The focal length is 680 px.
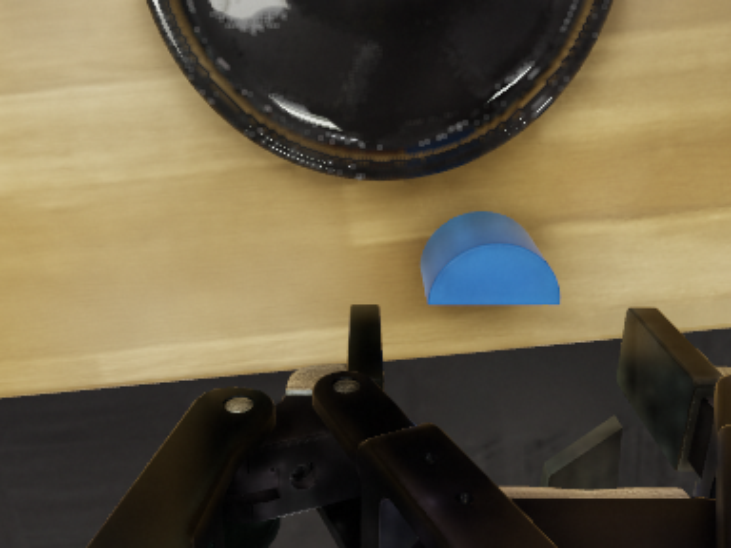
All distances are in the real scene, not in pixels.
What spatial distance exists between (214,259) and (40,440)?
1054mm

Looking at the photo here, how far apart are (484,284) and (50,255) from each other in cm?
13.1

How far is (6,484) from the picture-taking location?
113.9 cm

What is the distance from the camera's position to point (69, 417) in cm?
109.3

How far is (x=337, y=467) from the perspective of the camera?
122 millimetres

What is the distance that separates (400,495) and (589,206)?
13.9cm

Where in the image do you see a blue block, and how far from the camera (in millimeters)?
[480,274], 180 millimeters

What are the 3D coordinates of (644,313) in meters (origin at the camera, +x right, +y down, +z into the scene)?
(0.066, 0.009, 0.160)

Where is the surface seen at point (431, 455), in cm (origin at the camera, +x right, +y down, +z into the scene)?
(0.9, 2.5, 9.5)

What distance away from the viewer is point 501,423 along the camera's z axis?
43.33 inches

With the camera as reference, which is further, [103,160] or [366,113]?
[103,160]

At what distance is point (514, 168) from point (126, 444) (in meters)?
1.05

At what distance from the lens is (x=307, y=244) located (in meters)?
0.21

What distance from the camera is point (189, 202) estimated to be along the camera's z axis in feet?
0.67

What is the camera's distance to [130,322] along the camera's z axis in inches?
8.54

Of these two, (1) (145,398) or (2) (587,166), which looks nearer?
(2) (587,166)

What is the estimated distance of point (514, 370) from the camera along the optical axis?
106.5 centimetres

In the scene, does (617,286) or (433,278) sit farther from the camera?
(617,286)
